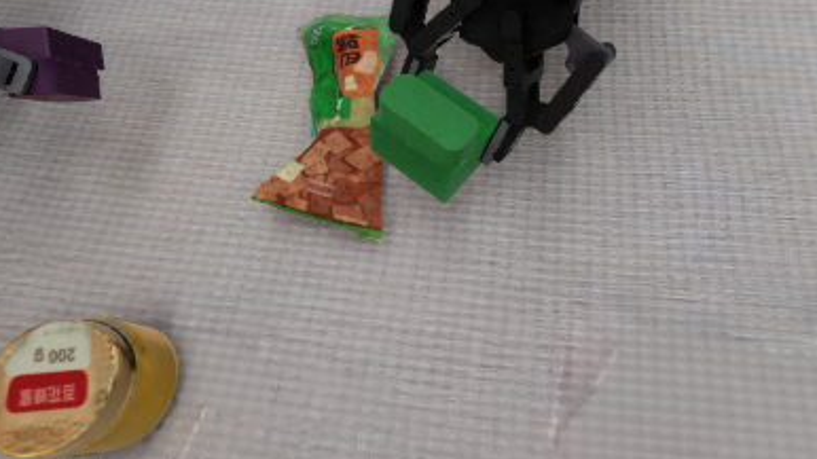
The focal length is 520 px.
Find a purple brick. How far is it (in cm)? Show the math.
Location: (56, 66)
Endpoints: (46, 25), (46, 101)
Size in the image = 101 − 25 = 76 px
Real size ≈ 4.6 cm
Depth = focal length × real size ÷ size in the image = 520 × 4.6 ÷ 76 = 31.5 cm
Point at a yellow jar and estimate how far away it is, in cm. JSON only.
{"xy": [123, 434], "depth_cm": 32.3}
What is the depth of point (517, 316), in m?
0.372
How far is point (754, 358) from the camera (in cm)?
35.2
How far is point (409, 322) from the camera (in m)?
0.376
